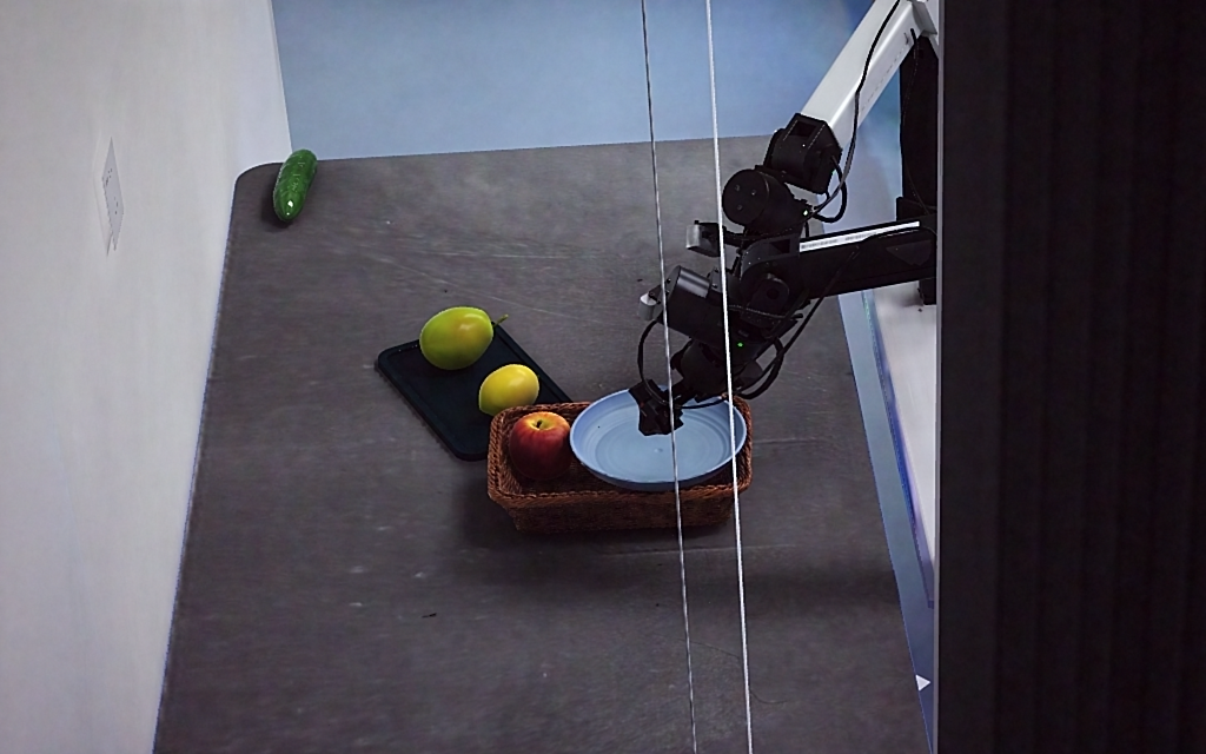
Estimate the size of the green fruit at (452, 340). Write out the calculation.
Real span ≈ 8.3 cm
Edge pixels: (436, 366), (474, 308)
Apparent span = √((474 - 436)² + (366 - 308)²) = 69 px
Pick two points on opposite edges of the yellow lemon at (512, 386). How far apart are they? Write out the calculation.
Real span ≈ 7.3 cm
Edge pixels: (479, 397), (539, 379)
Apparent span = √((539 - 479)² + (397 - 379)²) = 63 px
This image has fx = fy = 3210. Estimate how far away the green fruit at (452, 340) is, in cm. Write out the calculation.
Distance from the camera = focal length × real span / apparent span = 3210 × 8.3 / 69 = 386.1 cm
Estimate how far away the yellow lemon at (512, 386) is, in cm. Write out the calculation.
Distance from the camera = focal length × real span / apparent span = 3210 × 7.3 / 63 = 372.0 cm
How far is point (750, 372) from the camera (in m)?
3.397
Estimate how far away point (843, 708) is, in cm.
326.6
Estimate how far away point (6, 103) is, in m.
2.748
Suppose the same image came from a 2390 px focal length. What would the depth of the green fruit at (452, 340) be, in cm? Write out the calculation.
Distance from the camera = focal length × real span / apparent span = 2390 × 8.3 / 69 = 287.5 cm
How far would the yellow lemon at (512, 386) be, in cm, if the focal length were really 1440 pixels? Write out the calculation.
Distance from the camera = focal length × real span / apparent span = 1440 × 7.3 / 63 = 166.9 cm
